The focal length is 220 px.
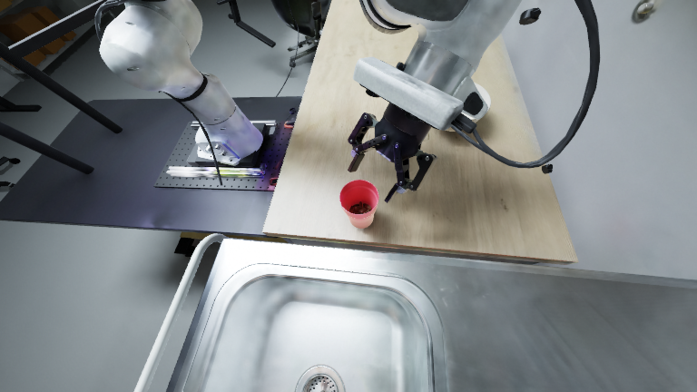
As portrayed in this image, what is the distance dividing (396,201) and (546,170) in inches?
11.88

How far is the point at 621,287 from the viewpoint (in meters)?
0.394

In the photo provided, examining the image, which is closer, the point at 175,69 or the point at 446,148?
the point at 175,69

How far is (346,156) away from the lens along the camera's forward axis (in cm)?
57.5

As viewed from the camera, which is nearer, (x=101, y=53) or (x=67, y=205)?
(x=101, y=53)

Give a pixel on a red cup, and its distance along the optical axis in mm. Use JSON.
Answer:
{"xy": [350, 197], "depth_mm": 454}

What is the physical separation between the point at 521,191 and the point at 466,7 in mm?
414

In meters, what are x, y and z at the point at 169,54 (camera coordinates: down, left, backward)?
(-0.273, 0.346, -0.417)

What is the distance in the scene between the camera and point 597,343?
0.362 m

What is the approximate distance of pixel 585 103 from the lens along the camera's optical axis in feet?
0.565

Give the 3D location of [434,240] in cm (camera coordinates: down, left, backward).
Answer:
(9.3, -18.1, -45.7)

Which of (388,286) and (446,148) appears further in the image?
(446,148)

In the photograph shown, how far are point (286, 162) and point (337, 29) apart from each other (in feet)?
2.120

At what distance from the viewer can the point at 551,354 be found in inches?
14.22

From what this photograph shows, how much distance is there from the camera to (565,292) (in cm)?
39.8

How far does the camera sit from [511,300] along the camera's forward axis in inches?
15.76

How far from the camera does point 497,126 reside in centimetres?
57.3

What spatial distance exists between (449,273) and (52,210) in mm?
1284
